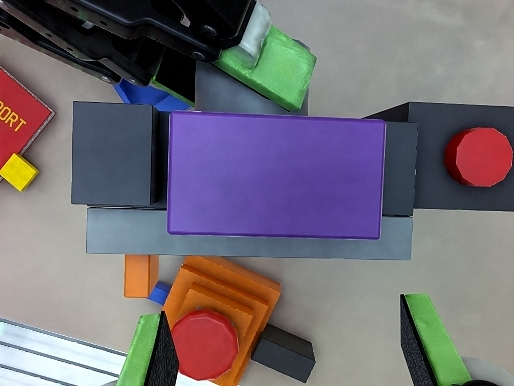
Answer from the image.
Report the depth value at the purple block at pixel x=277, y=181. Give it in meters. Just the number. 0.102
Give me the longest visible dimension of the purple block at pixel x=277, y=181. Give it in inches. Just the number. 1.8
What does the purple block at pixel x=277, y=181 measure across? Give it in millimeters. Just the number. 26
